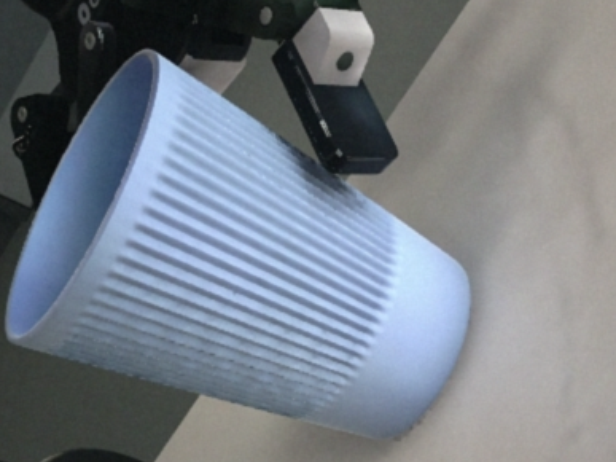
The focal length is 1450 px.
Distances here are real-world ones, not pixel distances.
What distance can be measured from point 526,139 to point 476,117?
0.119 ft

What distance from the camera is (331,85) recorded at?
0.371m

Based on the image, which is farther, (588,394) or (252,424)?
(252,424)

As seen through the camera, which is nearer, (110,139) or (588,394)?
(588,394)

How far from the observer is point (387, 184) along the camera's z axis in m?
0.474

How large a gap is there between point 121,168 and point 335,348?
87 mm

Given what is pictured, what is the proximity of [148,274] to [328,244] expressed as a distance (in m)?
0.048

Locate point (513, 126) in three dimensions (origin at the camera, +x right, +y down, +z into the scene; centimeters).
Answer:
(5.8, -3.0, 41.3)

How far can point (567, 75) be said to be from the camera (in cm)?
39.8

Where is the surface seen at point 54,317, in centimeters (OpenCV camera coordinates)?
(-6.0, 2.1, 34.3)

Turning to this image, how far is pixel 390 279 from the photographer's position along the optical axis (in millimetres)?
373

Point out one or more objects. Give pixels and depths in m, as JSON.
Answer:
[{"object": "blue cup", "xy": [180, 190], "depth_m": 0.342}]

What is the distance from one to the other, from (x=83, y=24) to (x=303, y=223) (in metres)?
0.119

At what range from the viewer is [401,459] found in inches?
15.23

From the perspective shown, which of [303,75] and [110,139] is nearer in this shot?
[303,75]

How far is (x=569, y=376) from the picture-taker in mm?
334

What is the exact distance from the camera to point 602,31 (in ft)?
1.283

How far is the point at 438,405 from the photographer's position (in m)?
0.382
